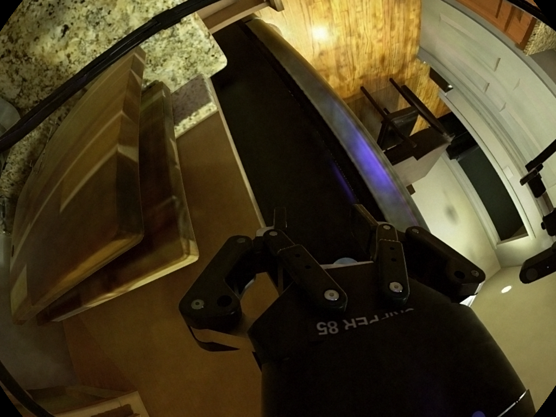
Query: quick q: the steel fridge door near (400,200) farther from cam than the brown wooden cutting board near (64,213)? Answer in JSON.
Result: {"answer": true}
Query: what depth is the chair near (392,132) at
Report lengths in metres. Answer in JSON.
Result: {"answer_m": 1.71}
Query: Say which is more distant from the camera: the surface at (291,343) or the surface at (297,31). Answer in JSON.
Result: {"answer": "surface at (297,31)"}
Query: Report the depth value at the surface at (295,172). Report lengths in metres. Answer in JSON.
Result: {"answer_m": 0.28}
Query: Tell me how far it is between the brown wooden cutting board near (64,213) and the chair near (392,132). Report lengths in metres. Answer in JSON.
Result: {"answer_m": 2.08}
